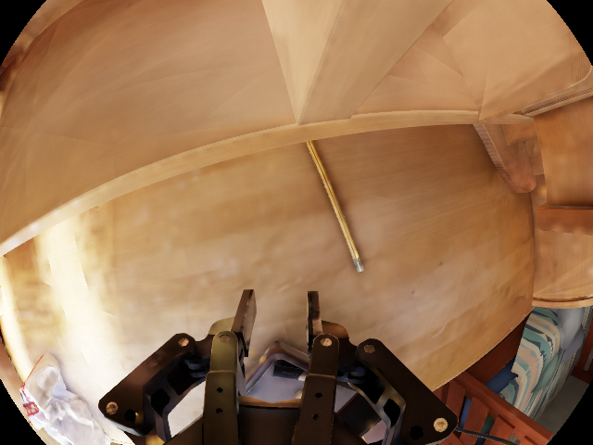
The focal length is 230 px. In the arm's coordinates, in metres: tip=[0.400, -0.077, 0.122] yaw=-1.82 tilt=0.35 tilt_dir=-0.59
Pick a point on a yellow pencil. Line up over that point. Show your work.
Yellow pencil: pixel (326, 182)
Spot straight below the gripper: (276, 271)
Error right in the image: about 0.050 m
Error up in the image: about 0.089 m
Image right, in the arm's axes = (cos(yaw), sin(yaw)) = (cos(-1.82), sin(-1.82)) = (-0.247, -0.969)
Image up, in the arm's axes = (-sin(yaw), cos(yaw)) = (0.969, -0.247)
Move = error right * image right + error up * image up = 0.050 * (-0.247, -0.969) + 0.089 * (0.969, -0.247) = (0.074, -0.070) m
Target = tip + move = (0.400, -0.077) + (0.074, -0.070) = (0.474, -0.147) m
Distance to move = sqrt(0.074^2 + (-0.070)^2) = 0.102 m
Lined up before moving (within 0.02 m)? 0.102 >= 0.02, so no
